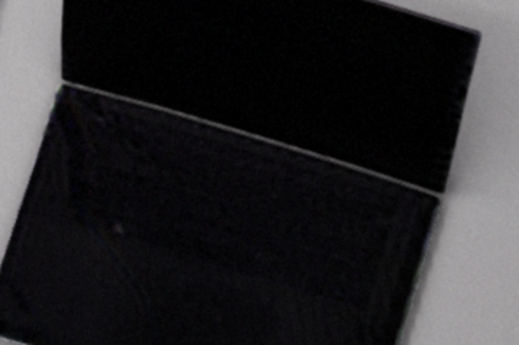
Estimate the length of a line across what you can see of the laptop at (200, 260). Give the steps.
Physical size: about 35.1 cm
Edges: (20, 204), (406, 325)
Size in the image = sqrt((406 - 20)^2 + (325 - 204)^2) = 405 px
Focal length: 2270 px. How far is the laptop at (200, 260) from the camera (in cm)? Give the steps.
Distance = focal length * physical size / size in the image = 2270 * 35.1 / 405 = 196.7 cm
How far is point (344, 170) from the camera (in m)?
1.973
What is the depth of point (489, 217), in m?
1.960
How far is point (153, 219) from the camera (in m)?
1.983
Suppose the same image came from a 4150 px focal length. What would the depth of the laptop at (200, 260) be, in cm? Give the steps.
Distance = focal length * physical size / size in the image = 4150 * 35.1 / 405 = 359.7 cm
